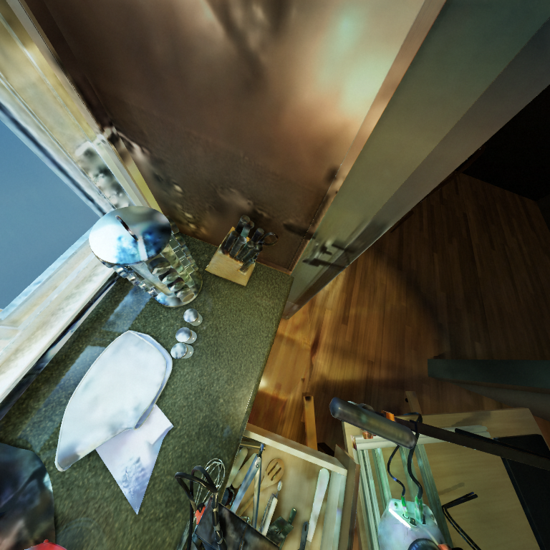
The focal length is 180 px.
Q1. Tell me the distance between the camera and the white paper at (130, 462).
A. 19.4 inches
B. 3.0 inches
C. 10.4 inches
D. 5.6 inches
A1. A

Q2. The knife block at (228, 258) closer than 40 inches to the lens?
A. Yes
B. No
A2. A

Q3. Is the point at (127, 442) more remote from the camera than the open wooden drawer at (344, 509)?
A. Yes
B. No
A3. B

Q4. i need the depth for the dark turner at (273, 536)
A. 7.5 inches
B. 22.9 inches
C. 10.8 inches
D. 15.8 inches
A4. B

Q5. Can you see whether the flat white slab at (101, 397) or the wooden slotted spoon at (266, 483) is farther from the camera?
A. the flat white slab
B. the wooden slotted spoon
A5. B

Q6. Quick one: the point at (304, 519) or the point at (131, 462), which is farther out from the camera?
A. the point at (304, 519)
B. the point at (131, 462)
A6. A

Q7. Is the point at (223, 512) more distant from the camera than 20 inches?
A. No
B. Yes
A7. A

